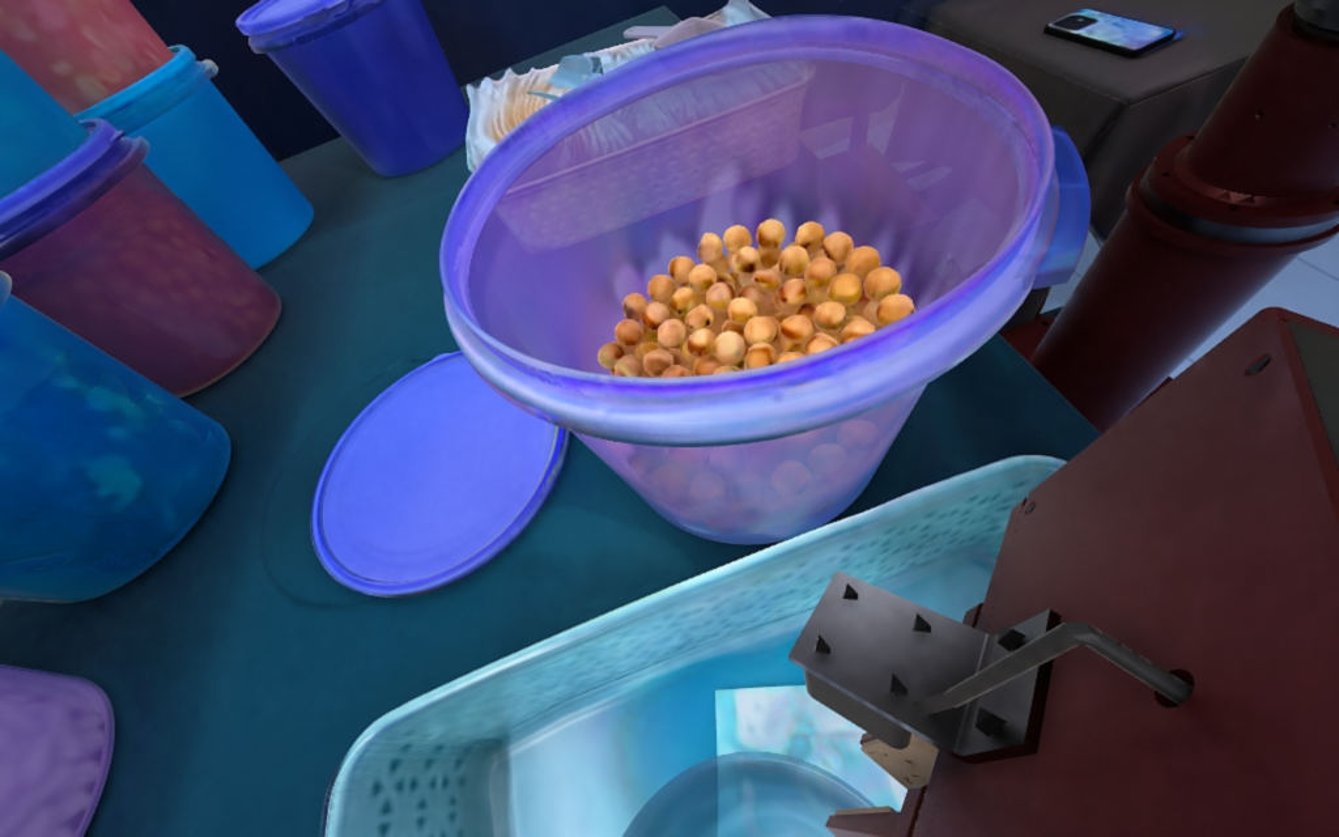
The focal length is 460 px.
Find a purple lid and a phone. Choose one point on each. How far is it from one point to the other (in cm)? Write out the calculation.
Purple lid: at (454, 481), depth ≈ 33.6 cm
Phone: at (1133, 37), depth ≈ 68.0 cm
Offset across the image ≈ 104.2 cm
Depth offset = 68.0 − 33.6 = 34.4 cm
Straight-line distance = √(offset across the image² + depth offset²) = √(104.2² + 34.4²) = 109.7 cm
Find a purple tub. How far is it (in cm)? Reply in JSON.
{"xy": [391, 117], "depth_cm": 59.2}
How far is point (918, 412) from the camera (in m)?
0.285
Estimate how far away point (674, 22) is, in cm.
73.9
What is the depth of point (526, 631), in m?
0.269
